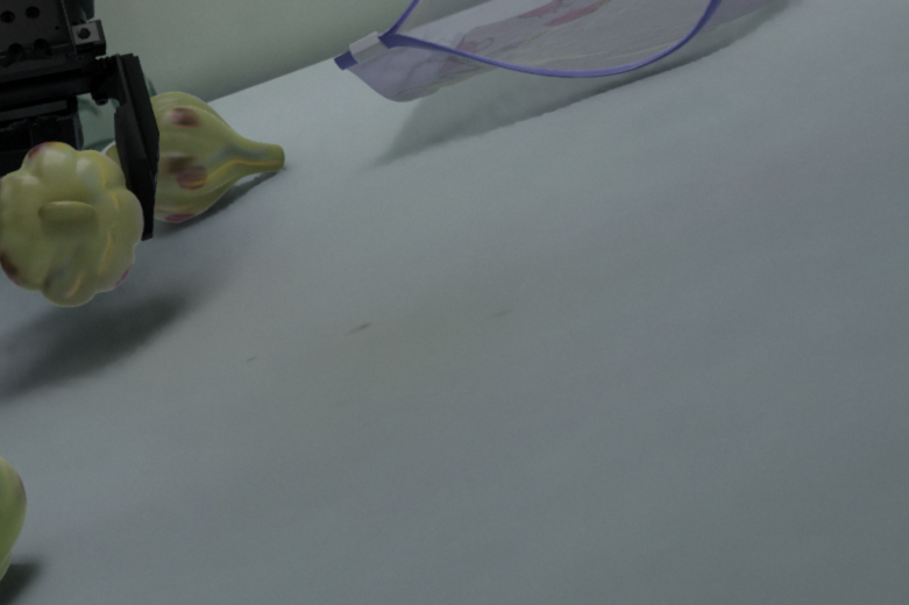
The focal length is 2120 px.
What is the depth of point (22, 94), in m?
0.87
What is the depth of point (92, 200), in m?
0.83
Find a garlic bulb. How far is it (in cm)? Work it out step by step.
Pixel: (86, 211)
Opposite edges: (28, 153), (100, 291)
Size in the image = √((100 - 28)² + (291 - 153)²) = 156 px
Actual size ≈ 6.2 cm
Depth = focal length × actual size / size in the image = 2120 × 6.2 / 156 = 84.3 cm
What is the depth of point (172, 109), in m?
1.02
